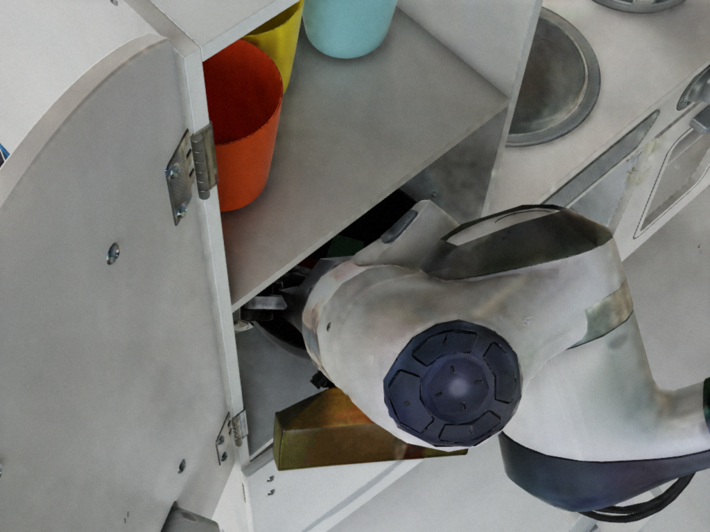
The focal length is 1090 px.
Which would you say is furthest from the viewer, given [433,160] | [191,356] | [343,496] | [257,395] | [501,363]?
[343,496]

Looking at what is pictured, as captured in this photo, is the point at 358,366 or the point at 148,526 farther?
the point at 148,526

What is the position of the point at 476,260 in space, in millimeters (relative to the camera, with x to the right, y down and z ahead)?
(67, -3, 600)

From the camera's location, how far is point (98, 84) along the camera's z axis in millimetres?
380

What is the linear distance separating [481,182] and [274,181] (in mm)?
197

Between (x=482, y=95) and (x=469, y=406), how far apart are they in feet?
0.816

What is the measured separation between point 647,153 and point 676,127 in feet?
0.123

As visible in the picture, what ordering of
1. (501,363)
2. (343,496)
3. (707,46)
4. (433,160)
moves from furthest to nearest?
(343,496) > (707,46) > (433,160) > (501,363)

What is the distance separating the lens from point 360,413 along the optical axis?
0.726 meters

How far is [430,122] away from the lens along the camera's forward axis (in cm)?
70.8

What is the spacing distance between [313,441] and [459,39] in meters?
0.285

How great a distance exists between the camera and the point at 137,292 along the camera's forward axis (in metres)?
0.487

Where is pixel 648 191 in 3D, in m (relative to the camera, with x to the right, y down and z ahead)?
(0.309, -0.078, 1.146)

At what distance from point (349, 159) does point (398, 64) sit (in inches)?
3.39

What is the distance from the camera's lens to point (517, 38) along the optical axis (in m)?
0.677

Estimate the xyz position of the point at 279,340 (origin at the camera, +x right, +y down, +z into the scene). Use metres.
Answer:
(-0.057, 0.056, 0.822)

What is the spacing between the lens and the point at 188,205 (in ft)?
1.710

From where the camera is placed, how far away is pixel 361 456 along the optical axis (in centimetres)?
73.7

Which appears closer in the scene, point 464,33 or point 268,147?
point 268,147

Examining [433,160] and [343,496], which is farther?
[343,496]

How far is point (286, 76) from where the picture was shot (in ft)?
2.268

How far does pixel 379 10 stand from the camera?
69.0 cm

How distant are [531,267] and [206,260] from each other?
176mm
